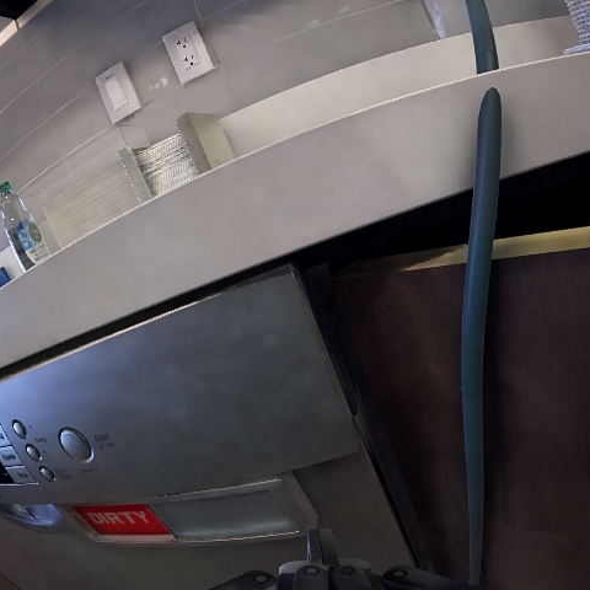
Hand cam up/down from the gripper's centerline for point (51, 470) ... Up.
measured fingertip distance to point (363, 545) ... 0.07 metres.
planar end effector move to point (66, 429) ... 0.13 metres to the left / 0.05 metres up.
